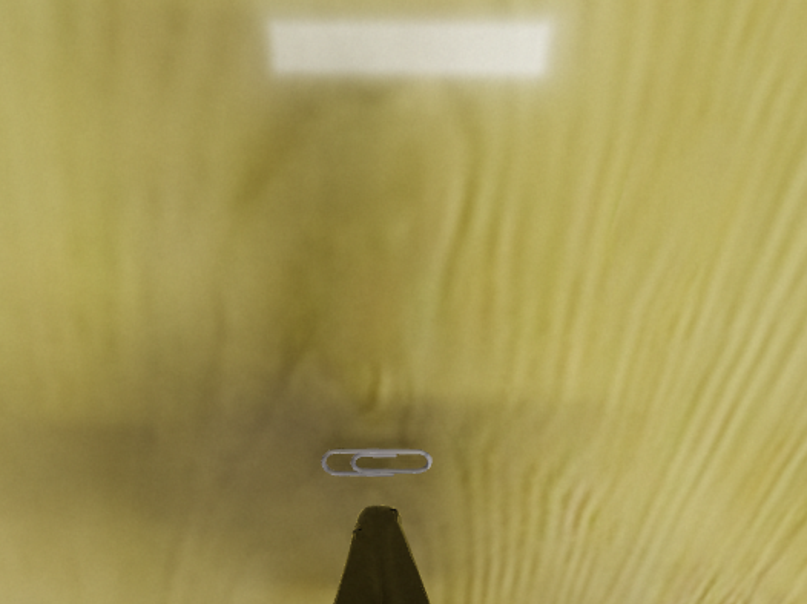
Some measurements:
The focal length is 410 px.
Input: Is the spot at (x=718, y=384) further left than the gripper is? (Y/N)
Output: N.
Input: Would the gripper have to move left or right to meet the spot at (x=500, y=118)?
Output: Right.
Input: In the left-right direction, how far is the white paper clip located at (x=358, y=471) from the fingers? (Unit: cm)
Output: Left by 0.5 centimeters.
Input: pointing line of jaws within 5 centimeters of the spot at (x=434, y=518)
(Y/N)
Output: Y.
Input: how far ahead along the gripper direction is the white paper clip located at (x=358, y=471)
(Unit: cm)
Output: 1.6 centimeters.
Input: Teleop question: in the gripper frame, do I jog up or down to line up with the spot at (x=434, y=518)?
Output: Down.
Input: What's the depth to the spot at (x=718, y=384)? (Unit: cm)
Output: 10.1 centimeters.
